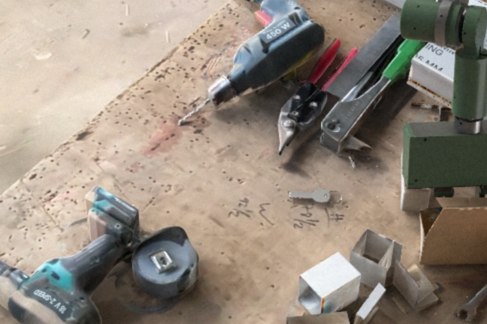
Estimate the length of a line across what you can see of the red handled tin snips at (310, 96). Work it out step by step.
Real size ≈ 4.6 cm
Edge pixels: (297, 89), (324, 105)
Apparent size = √((324 − 297)² + (105 − 89)²) = 31 px
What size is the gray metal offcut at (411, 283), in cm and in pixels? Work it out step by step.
Real size ≈ 6.8 cm
Edge pixels: (395, 262), (428, 304)
Apparent size = √((428 − 395)² + (304 − 262)²) = 53 px
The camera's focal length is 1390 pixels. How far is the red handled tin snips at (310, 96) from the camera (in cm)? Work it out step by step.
Depth = focal length × real size / apparent size = 1390 × 4.6 / 31 = 206.3 cm
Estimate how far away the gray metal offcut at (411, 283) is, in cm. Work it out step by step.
Depth = focal length × real size / apparent size = 1390 × 6.8 / 53 = 178.3 cm
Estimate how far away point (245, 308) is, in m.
1.732
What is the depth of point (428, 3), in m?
1.669
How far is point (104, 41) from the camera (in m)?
3.277
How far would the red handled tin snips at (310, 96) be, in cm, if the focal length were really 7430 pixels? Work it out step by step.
Depth = focal length × real size / apparent size = 7430 × 4.6 / 31 = 1102.5 cm
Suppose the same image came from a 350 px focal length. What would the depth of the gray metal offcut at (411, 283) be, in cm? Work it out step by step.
Depth = focal length × real size / apparent size = 350 × 6.8 / 53 = 44.9 cm
